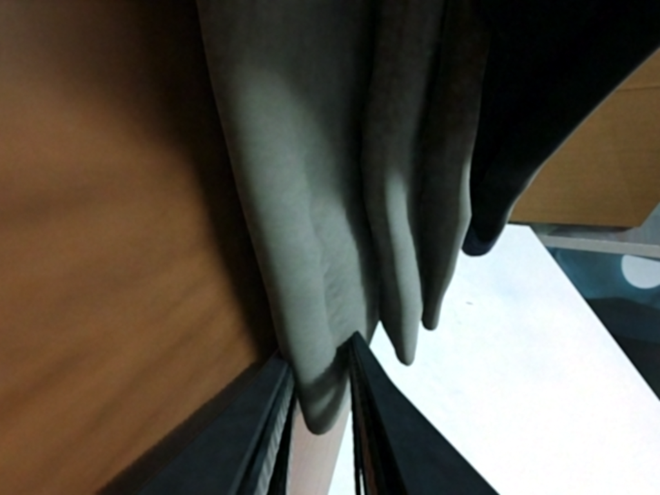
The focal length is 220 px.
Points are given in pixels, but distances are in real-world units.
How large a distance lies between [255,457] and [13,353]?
1.67 inches

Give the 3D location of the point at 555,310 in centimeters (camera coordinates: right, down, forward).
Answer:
(41.5, 11.6, 39.8)

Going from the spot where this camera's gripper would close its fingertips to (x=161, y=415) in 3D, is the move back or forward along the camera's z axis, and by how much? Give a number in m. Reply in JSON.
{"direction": "back", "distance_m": 0.045}

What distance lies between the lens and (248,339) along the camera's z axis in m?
0.074

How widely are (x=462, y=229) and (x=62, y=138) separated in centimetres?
9.1

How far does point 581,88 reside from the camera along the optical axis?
1.67 inches

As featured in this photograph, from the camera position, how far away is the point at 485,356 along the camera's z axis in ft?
1.108

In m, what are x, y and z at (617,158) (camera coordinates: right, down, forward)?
(0.682, -0.212, 0.512)

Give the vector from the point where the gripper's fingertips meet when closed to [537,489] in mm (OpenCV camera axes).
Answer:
(217, 208, 129)

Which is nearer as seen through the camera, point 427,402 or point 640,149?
point 427,402

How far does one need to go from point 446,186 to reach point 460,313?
0.430m

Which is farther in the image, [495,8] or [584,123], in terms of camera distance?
[584,123]

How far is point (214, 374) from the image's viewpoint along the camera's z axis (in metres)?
0.062

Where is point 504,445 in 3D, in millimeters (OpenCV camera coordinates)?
(203, 231, 251)

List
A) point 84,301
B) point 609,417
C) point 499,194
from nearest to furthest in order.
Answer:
1. point 84,301
2. point 499,194
3. point 609,417

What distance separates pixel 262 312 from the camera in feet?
0.261

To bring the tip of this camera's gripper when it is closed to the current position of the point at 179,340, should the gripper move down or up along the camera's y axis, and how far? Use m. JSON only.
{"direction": "up", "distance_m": 0.020}

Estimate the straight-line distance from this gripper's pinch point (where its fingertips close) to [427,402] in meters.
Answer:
0.292

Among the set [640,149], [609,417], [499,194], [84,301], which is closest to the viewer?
[84,301]

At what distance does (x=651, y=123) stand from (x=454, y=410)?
2.432 ft

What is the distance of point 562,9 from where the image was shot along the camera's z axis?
3.6 centimetres

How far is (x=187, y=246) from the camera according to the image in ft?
0.163

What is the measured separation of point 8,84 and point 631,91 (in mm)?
851

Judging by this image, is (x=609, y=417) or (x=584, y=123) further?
(x=584, y=123)

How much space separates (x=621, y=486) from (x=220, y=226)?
442 mm

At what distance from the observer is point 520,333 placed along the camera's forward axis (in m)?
0.365

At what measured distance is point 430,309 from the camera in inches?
4.02
